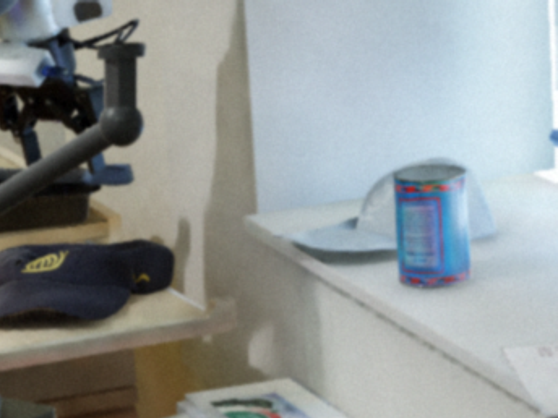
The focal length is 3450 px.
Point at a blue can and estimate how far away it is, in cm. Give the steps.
Pixel: (433, 237)
Opposite edges: (429, 165), (435, 288)
Apparent span = √((435 − 429)² + (288 − 165)²) = 123 px
Real span ≈ 13.0 cm
Distance from the camera = focal length × real span / apparent span = 3450 × 13.0 / 123 = 364.6 cm
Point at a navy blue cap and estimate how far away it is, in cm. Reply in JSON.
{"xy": [67, 282], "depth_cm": 384.7}
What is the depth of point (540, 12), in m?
3.941
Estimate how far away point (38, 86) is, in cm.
365.5
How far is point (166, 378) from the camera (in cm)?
435.5
